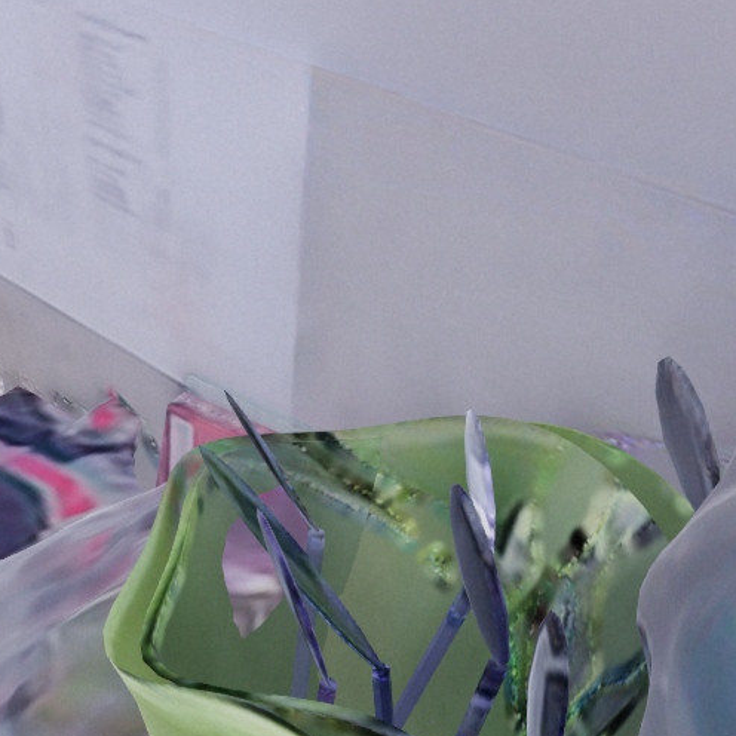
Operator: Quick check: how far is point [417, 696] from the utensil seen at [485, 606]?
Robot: 9.5 centimeters
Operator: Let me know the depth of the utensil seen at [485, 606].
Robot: 26.1 centimeters
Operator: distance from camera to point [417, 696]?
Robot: 34.1 centimeters
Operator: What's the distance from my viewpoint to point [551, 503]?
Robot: 31.7 centimeters
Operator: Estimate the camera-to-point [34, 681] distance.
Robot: 32.3 centimeters
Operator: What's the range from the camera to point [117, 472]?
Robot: 52.4 centimeters
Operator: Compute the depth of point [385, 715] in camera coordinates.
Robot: 31.5 centimeters
